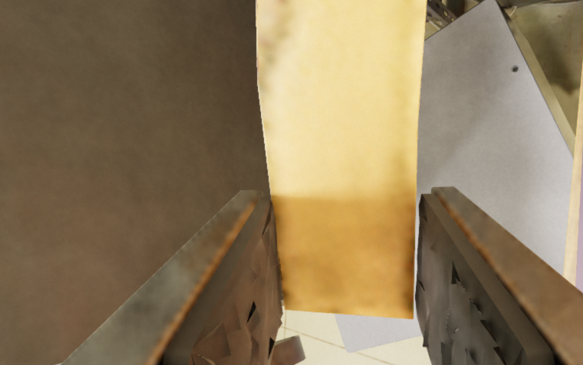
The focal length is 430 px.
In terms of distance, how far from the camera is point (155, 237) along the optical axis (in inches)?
8.78

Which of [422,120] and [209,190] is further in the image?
[422,120]

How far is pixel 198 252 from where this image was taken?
0.050 m

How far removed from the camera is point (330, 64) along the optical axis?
6.5cm

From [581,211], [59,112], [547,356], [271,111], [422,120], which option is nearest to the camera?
[547,356]

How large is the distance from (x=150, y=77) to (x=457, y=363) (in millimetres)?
256

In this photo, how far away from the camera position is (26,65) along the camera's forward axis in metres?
0.215

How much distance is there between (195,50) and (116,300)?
0.181 m

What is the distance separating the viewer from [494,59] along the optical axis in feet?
2.457

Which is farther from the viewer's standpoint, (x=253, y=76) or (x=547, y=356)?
(x=253, y=76)

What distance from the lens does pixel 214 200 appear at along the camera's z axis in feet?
0.855

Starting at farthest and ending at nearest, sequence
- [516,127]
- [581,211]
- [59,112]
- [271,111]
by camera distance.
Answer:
[516,127] > [581,211] > [59,112] > [271,111]

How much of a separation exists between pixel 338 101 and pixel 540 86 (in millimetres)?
801

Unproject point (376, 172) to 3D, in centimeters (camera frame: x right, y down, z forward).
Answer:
(1.4, -0.2, 6.8)

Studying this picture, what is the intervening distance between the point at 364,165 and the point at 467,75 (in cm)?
80.5

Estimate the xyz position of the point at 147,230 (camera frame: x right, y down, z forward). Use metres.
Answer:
(-0.072, 0.024, 0.222)

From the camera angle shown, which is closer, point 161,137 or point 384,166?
point 384,166

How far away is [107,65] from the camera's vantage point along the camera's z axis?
248mm

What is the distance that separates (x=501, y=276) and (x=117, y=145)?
22.2 cm

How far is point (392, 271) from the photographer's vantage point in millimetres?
72

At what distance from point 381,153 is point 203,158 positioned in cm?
21.3

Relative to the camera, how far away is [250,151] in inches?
11.93

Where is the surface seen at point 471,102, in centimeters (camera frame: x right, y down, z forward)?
(33.5, -14.9, 77.4)
